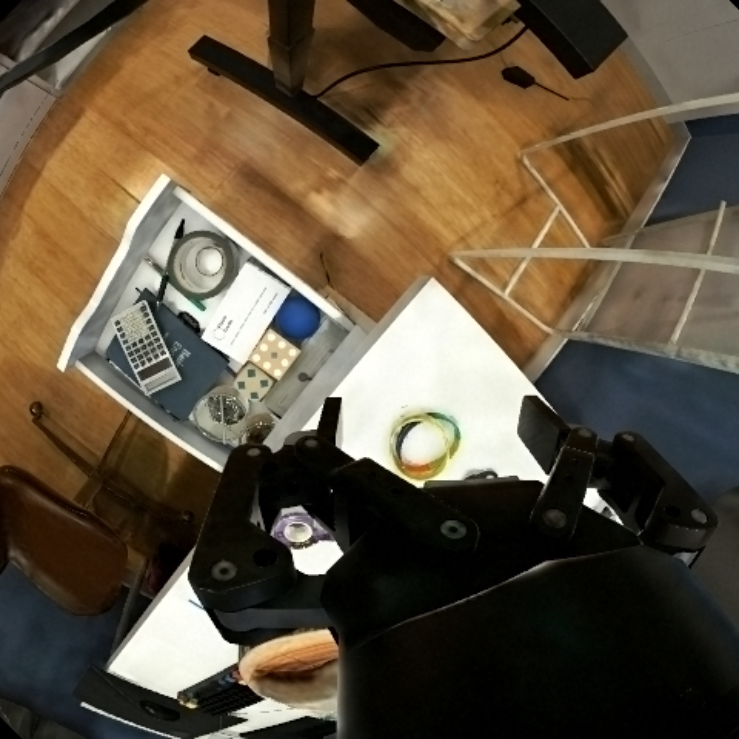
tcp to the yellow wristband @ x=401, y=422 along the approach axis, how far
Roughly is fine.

around 13 centimetres

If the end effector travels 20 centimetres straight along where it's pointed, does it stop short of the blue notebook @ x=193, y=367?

yes

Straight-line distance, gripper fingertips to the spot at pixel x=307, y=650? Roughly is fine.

around 39 centimetres

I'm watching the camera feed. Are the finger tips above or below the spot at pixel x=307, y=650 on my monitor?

above

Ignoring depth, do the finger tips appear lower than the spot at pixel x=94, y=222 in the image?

yes

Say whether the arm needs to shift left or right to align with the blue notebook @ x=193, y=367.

left

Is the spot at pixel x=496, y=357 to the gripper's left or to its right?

right

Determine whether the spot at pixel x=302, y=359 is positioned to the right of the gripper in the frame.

no

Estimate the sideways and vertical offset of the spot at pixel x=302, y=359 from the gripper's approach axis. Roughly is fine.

left 13 centimetres; down 9 centimetres

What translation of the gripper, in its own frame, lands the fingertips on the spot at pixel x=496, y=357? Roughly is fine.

right 10 centimetres; down 3 centimetres; forward 17 centimetres

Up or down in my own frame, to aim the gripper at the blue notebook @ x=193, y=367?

down

